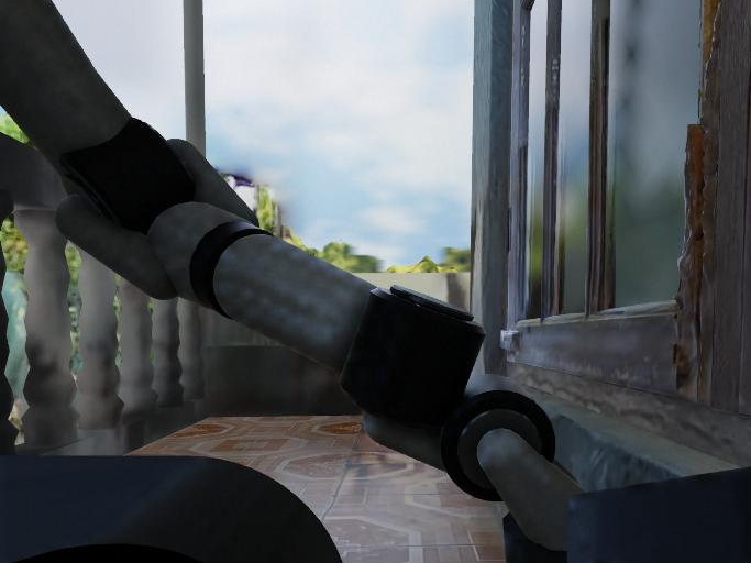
How far must I translate sideways so my jaws align with point [676, 467]?
right: 6.9 inches
How far across, left or right, is point [78, 238] from the jaws?
left: 8.9 inches
how much do i slide the jaws over and up or down so they're lined up on point [177, 185]
left: 6.4 inches, up: 4.4 inches
For pointing straight at point [78, 238], is the needed shift up or down in the camera frame?
up
